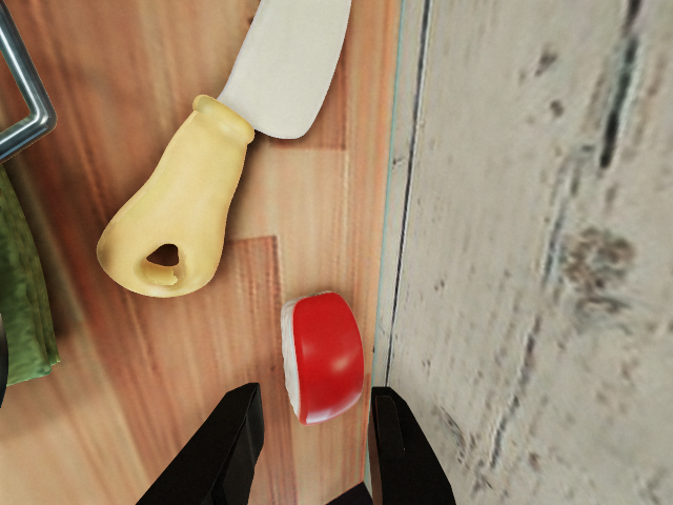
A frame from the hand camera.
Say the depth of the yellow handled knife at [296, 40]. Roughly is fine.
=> 7 cm
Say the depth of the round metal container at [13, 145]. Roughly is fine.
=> 4 cm
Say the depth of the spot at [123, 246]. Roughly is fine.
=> 6 cm
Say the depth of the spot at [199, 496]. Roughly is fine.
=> 5 cm
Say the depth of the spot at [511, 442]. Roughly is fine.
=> 7 cm
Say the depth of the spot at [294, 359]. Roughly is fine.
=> 9 cm
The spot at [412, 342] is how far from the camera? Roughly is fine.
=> 11 cm
